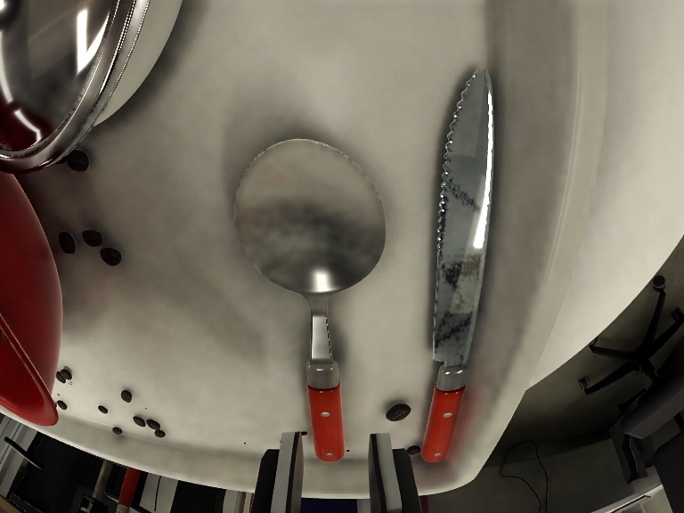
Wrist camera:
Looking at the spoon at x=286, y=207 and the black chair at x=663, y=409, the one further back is the black chair.
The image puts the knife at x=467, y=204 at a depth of 0.091 m.
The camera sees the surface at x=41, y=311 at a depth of 0.081 m.
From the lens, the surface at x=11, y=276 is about 0.065 m away.
